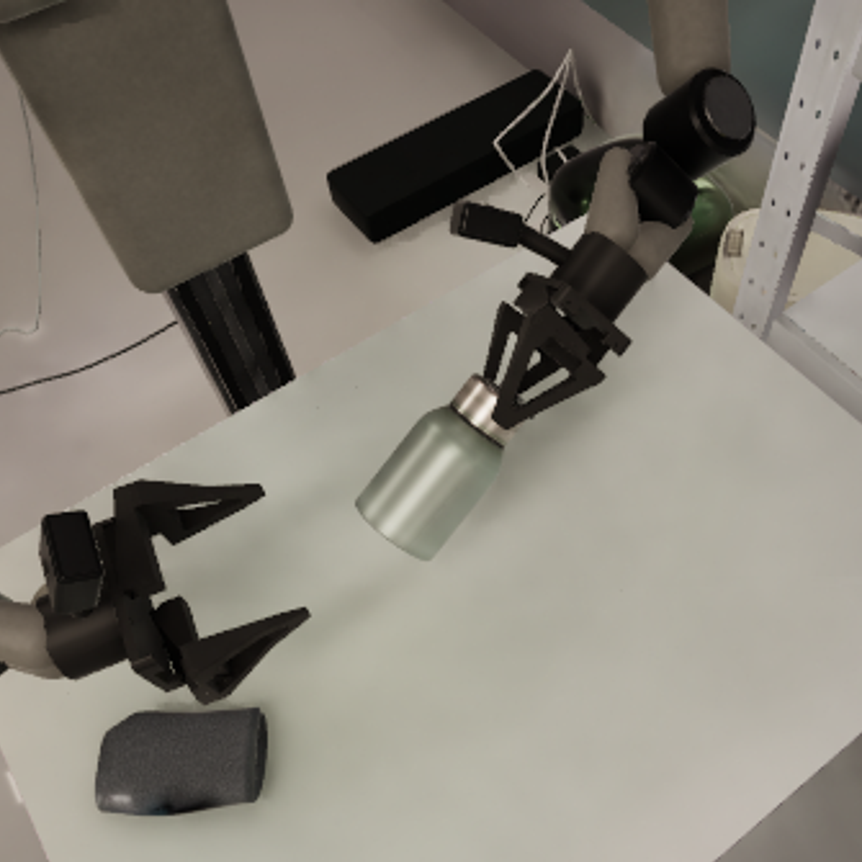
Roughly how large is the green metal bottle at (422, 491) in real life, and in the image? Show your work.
Actual size ≈ 9.8 cm
Endpoints: (385, 539), (473, 429)
Size in pixels = √((473 - 385)² + (539 - 429)²) = 141 px
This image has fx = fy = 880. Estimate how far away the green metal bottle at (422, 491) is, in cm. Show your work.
Distance from the camera = focal length · actual size / size in pixels = 880 · 9.8 / 141 = 61.2 cm
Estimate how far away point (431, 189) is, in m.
2.068
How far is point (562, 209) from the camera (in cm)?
186.9
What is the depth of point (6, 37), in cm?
60.9
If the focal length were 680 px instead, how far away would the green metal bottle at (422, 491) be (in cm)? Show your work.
Distance from the camera = focal length · actual size / size in pixels = 680 · 9.8 / 141 = 47.3 cm
